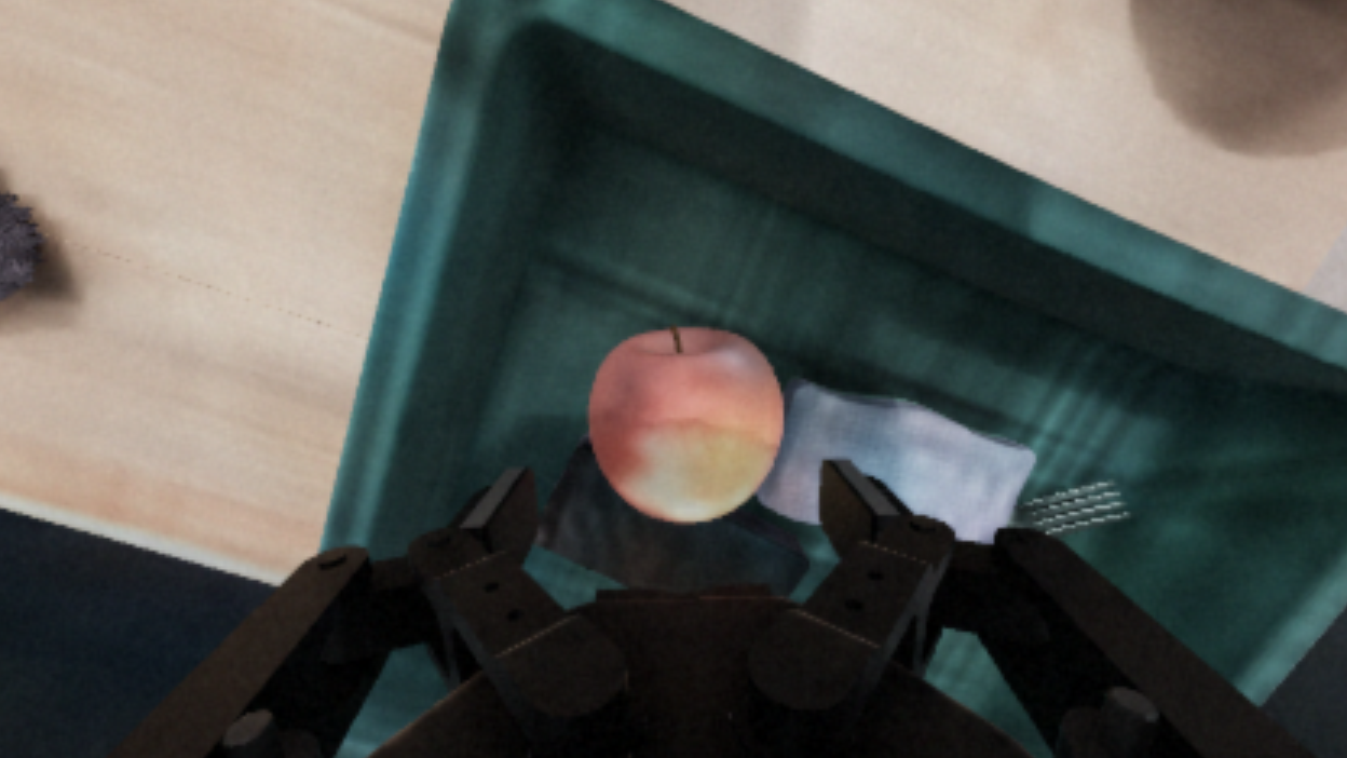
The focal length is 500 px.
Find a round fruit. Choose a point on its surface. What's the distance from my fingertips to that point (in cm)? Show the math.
Where the fingertips would meet: pixel (677, 488), depth ≈ 15.5 cm
Round fruit: pixel (701, 387), depth ≈ 15.9 cm
Ahead = object depth - fingertip depth = 15.9 - 15.5 = 0.4 cm
Right of the fingertips ≈ 0.8 cm
Down from the fingertips ≈ -3.1 cm
Distance = √(ahead² + right² + down²) = √(0.4² + 0.8² + (-3.1)²) = 3.2 cm
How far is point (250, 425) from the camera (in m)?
0.23
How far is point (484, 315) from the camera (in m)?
0.18
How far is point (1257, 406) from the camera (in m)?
0.20
